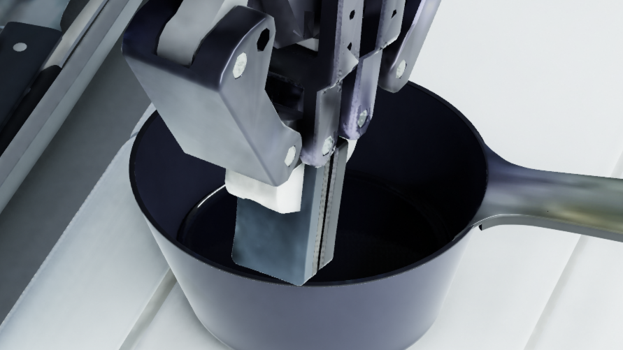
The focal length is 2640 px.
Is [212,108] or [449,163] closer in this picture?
[212,108]

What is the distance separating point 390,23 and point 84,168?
0.425m

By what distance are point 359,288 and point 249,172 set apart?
0.089 m

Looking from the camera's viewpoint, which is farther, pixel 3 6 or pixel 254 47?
pixel 3 6

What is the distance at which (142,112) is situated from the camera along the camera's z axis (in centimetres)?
106.6

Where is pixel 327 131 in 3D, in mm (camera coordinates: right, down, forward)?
(4, -10, 635)

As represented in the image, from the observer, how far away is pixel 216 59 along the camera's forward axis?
575 mm

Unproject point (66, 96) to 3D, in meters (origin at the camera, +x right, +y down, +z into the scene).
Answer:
(-0.096, -0.031, 1.033)

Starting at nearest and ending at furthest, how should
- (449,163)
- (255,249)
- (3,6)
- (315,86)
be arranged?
(315,86), (255,249), (449,163), (3,6)

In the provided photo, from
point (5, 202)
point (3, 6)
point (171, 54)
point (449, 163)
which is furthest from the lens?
point (3, 6)

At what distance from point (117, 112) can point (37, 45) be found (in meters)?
0.044

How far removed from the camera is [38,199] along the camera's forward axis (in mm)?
1034

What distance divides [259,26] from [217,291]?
146 mm

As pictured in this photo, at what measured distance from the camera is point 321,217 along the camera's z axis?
65.8cm

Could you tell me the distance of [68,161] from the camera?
1.048 m

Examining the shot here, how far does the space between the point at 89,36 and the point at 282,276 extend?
0.403 meters

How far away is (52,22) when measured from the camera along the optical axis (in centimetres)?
108.8

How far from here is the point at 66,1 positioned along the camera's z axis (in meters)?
1.098

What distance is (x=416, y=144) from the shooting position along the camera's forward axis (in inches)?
29.76

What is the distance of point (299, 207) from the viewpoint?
0.651 m

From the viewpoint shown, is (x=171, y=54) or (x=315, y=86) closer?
(x=171, y=54)

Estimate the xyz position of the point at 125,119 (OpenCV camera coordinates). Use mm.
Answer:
(-75, -22, 1063)

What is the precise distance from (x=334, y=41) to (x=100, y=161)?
444 mm
